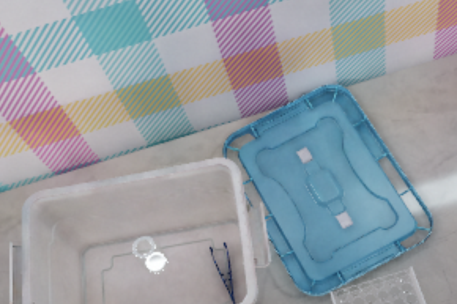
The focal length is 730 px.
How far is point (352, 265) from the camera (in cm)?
115.3
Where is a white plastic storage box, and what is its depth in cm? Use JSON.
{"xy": [66, 285], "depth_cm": 113.9}
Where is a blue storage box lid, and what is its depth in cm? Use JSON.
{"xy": [320, 207], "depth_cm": 119.8}
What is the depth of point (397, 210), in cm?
117.7
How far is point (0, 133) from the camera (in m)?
1.16
